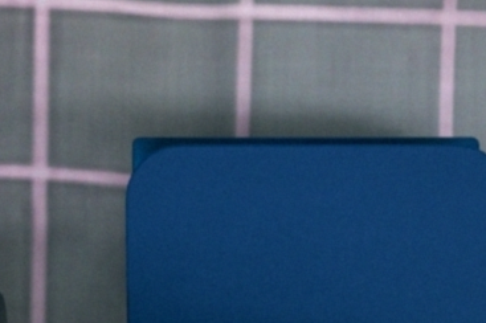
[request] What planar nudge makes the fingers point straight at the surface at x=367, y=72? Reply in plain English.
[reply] 3 cm to the right and 4 cm up should do it.
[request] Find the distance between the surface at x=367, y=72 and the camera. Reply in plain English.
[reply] It's about 18 cm away.
